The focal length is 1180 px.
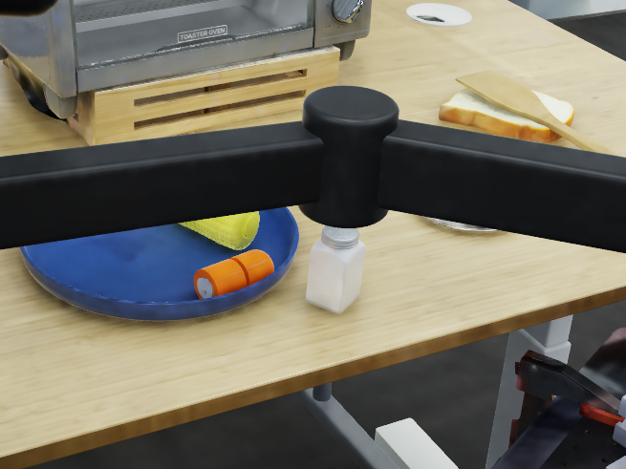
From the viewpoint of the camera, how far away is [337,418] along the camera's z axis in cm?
202.9

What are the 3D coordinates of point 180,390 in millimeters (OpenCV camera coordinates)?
(-98, 115, 875)

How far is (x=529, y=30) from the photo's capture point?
63.94 inches

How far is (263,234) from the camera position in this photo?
1.077 m

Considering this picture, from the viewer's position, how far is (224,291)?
954 millimetres

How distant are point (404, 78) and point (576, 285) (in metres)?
0.475

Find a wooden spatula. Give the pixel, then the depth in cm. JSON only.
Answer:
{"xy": [502, 91], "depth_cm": 133.5}

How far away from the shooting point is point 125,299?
3.180ft

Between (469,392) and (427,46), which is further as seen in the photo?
(469,392)

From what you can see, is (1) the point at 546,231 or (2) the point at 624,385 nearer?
(1) the point at 546,231

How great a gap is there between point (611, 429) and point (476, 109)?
0.448 meters

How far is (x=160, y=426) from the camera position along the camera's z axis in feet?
2.820

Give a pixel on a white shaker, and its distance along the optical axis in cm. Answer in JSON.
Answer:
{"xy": [325, 283], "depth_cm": 96.9}

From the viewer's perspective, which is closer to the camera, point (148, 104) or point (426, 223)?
point (426, 223)

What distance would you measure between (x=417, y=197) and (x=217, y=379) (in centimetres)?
43.9

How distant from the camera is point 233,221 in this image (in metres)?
1.025

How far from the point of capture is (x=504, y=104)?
1308 millimetres

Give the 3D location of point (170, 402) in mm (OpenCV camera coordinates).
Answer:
(-104, 122, 862)

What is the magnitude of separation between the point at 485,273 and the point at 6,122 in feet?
1.783
